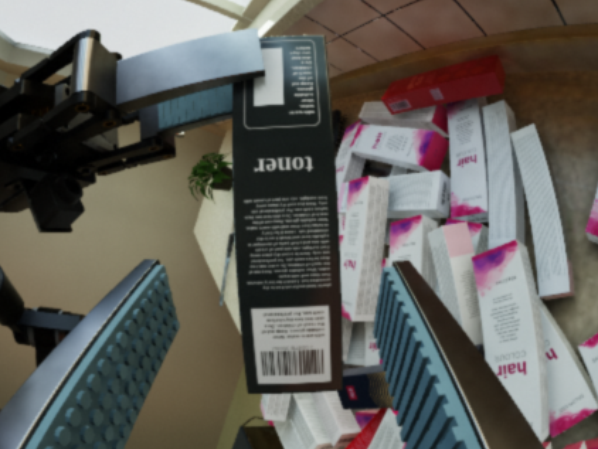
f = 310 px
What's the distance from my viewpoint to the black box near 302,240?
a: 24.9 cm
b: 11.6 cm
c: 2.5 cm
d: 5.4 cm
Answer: b
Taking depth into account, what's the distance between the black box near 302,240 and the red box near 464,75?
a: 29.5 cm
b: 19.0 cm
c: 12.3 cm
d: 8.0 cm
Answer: a
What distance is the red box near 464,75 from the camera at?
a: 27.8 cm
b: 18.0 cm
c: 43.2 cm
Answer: a
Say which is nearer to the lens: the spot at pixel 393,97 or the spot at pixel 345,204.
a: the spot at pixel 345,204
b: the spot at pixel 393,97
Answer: b
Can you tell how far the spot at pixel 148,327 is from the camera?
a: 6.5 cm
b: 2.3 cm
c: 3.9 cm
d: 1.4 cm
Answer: a
